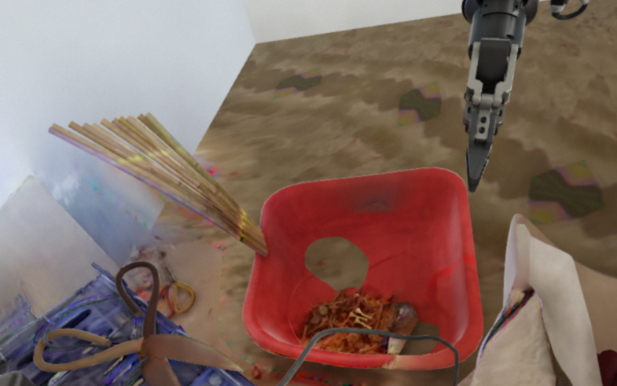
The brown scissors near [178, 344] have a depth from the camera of 398mm.
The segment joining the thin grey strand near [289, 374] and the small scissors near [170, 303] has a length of 821mm.
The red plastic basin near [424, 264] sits 986mm from the camera.
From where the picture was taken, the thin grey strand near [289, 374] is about 309mm away.
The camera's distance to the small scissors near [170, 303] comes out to 1067mm.
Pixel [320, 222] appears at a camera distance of 1138mm.
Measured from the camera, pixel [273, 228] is 1058mm away.
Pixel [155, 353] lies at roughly 399mm from the camera.
